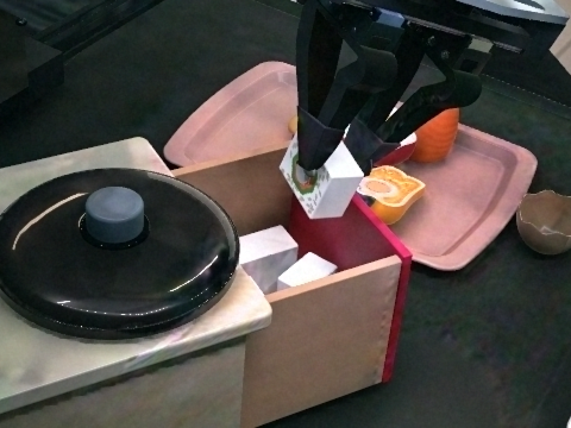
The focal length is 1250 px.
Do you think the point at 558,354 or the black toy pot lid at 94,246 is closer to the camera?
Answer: black toy pot lid at 94,246
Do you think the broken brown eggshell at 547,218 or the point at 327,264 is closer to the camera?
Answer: point at 327,264
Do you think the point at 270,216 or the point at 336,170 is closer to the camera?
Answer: point at 336,170
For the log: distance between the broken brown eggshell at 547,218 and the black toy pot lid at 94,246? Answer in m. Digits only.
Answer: 0.339
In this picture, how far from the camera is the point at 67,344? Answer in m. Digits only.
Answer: 0.536
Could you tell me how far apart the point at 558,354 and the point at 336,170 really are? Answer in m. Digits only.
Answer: 0.203
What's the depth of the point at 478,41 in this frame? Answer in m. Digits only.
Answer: 0.572
